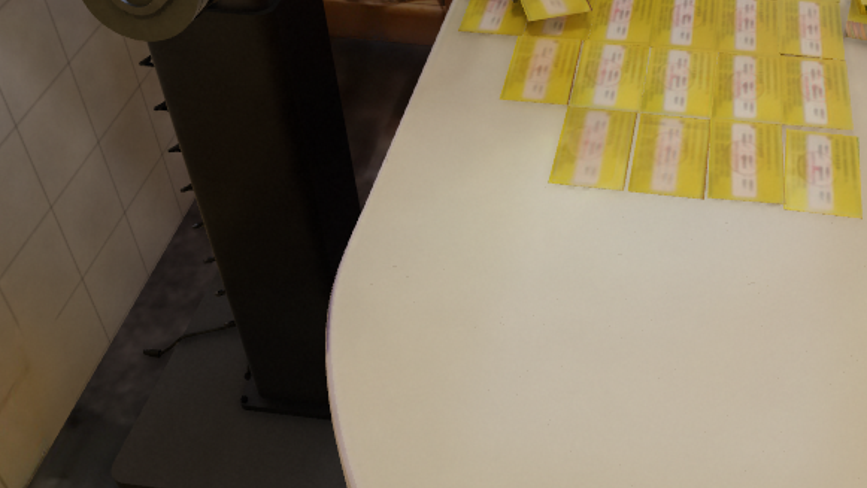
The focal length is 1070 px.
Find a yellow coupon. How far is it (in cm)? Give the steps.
Location: (679, 78)
Edges: (646, 79), (714, 86)
Size in pixels = sqrt((714 - 646)^2 + (86 - 79)^2) = 68 px
Real size: about 5.4 cm
Depth = focal length * real size / size in pixels = 1070 * 5.4 / 68 = 85.0 cm
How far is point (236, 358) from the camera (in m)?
1.68
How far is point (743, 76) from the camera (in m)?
0.85
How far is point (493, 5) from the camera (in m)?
0.93
